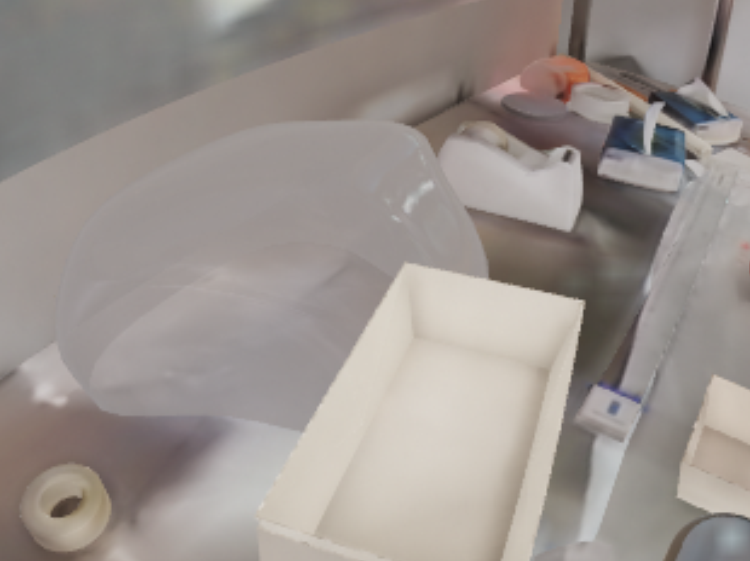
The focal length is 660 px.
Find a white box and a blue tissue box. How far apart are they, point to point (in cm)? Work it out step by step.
White box: at (443, 371), depth: about 29.1 cm
Blue tissue box: at (627, 148), depth: about 64.0 cm
Difference across the image: about 31.4 cm
Depth difference = 64.0 - 29.1 = 34.9 cm
Distance = sqrt(difference across the image^2 + depth difference^2) = sqrt(31.4^2 + 34.9^2) = 46.9 cm
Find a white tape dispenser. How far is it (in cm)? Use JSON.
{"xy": [555, 182], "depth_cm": 55.5}
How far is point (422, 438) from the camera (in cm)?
26.1
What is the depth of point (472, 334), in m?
0.30
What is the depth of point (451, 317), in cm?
29.8
